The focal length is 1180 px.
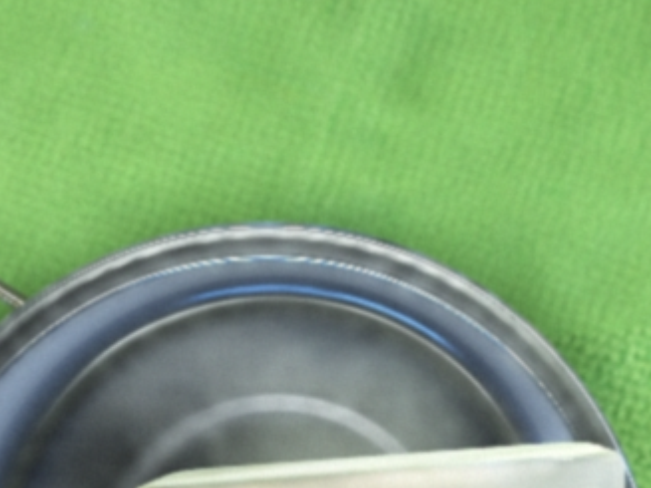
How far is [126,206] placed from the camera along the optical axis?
181 millimetres

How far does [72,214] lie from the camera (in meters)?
0.181

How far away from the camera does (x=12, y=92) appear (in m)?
0.184

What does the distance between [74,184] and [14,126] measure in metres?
0.013

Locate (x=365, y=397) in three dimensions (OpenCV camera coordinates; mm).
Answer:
(6, 23, 176)

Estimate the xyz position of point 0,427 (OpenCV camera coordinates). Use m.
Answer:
(-0.045, 0.026, 0.167)

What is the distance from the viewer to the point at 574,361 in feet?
0.584

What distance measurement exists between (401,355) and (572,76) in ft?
0.166

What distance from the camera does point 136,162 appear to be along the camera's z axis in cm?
18.2

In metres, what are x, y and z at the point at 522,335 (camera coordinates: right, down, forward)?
(0.025, 0.012, 0.148)

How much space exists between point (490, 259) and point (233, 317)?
40mm

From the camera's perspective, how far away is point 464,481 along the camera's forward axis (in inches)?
3.81

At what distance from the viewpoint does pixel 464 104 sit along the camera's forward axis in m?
0.182

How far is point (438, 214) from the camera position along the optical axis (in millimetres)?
181

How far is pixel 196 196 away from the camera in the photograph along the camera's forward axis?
181 mm
